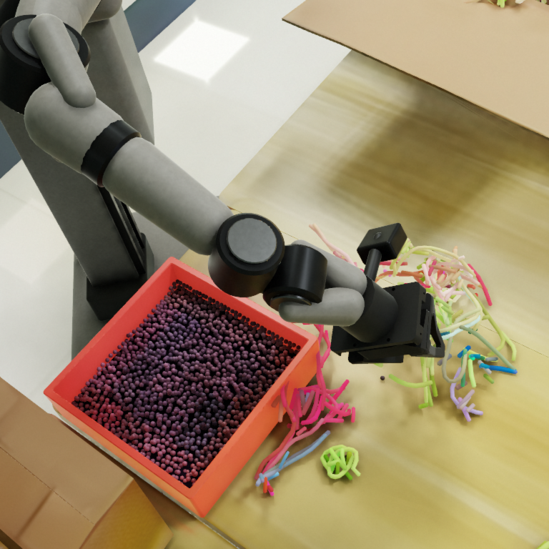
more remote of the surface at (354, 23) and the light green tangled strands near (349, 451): The surface at (354, 23)
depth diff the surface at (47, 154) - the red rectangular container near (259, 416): 487 millimeters
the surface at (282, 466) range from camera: 918 millimeters
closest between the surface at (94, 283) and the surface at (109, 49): The surface at (109, 49)
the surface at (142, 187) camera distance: 750 millimeters
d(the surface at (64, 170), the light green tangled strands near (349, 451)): 778 millimeters
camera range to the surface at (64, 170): 1424 millimeters
